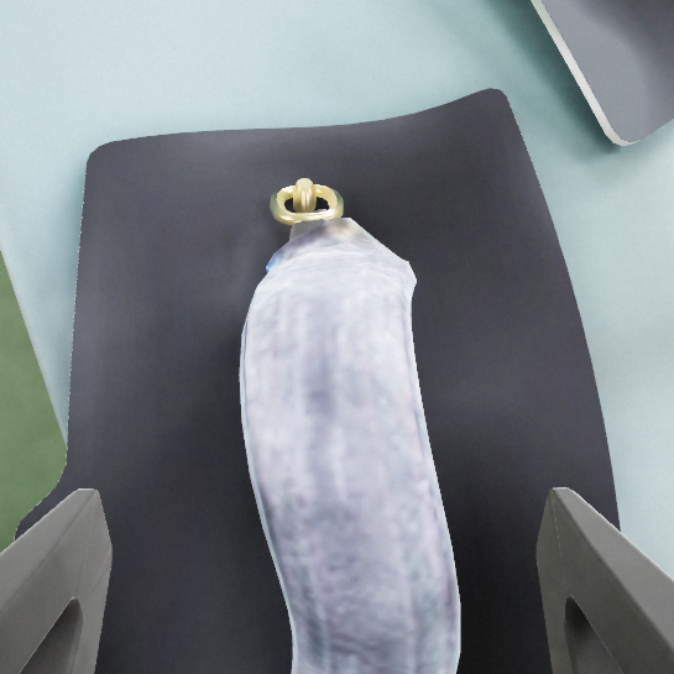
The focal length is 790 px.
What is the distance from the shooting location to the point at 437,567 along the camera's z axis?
0.120 metres

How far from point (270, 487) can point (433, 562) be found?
27 mm

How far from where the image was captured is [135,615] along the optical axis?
160 millimetres

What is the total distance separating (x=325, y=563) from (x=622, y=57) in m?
0.182

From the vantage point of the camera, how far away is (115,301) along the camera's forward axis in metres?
0.192

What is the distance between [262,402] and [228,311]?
71mm

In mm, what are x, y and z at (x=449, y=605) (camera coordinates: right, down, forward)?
(18, 42, 123)

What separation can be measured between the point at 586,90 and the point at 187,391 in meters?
0.144

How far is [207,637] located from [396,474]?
0.227 ft

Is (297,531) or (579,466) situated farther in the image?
(579,466)

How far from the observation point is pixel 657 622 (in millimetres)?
78

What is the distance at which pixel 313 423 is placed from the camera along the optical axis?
0.118 metres

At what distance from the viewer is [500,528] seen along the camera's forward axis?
0.170 m

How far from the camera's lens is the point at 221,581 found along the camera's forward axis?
0.531 feet

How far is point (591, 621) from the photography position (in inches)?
3.68

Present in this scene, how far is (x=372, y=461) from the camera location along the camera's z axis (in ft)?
0.381

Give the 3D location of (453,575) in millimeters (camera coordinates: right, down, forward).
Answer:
(18, 38, 124)

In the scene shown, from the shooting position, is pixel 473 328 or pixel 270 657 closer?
pixel 270 657

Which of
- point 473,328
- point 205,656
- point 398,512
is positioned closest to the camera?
point 398,512

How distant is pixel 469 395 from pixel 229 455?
0.055 m

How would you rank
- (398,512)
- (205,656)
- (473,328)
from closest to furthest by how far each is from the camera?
(398,512) → (205,656) → (473,328)

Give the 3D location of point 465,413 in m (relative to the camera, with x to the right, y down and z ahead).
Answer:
(0.029, 0.017, 0.178)

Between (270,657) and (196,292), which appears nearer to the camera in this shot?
(270,657)
